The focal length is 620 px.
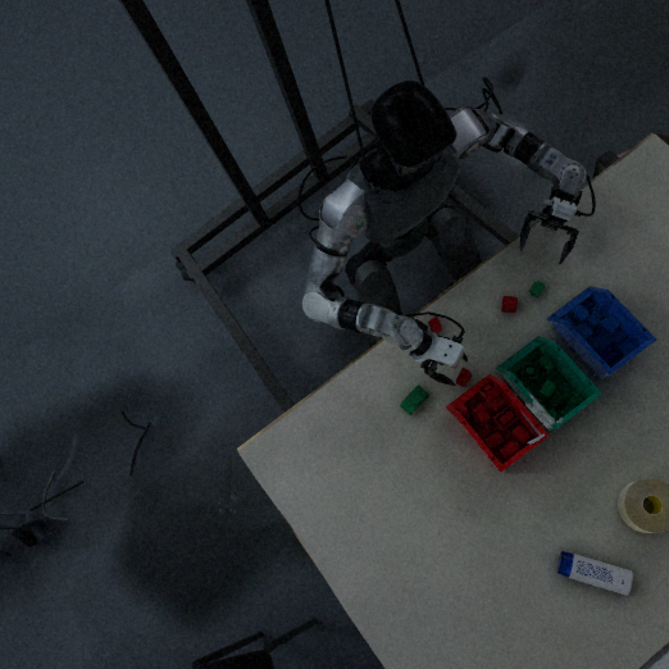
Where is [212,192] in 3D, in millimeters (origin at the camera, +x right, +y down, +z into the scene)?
(-490, -567, 2532)

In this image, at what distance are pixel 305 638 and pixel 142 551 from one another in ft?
2.071

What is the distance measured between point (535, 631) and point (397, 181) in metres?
0.884

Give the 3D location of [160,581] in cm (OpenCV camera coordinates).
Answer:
(-58.1, 82.7, 207.3)

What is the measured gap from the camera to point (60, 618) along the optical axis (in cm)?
209.6

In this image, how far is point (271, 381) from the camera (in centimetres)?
209.5

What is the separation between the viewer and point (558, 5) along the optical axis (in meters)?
2.512

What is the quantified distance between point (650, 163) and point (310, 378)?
1259 mm

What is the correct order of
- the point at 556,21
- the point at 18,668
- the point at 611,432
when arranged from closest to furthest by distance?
the point at 611,432, the point at 18,668, the point at 556,21

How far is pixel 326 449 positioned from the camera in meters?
1.333

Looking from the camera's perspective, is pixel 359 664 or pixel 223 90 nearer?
pixel 359 664

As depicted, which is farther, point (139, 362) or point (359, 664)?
point (139, 362)

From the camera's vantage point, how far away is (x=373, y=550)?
1.248 metres

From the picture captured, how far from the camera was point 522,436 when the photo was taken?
1.210 m

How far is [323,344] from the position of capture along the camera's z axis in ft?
7.334

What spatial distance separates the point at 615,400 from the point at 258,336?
135.4 centimetres

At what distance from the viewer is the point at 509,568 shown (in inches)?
46.84

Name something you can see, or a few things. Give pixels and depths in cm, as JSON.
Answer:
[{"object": "tape roll", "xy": [627, 499], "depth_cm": 114.3}, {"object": "red bin", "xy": [453, 409], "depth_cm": 125.4}, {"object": "blue bin", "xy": [613, 304], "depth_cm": 124.3}, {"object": "green bin", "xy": [574, 378], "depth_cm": 123.5}]
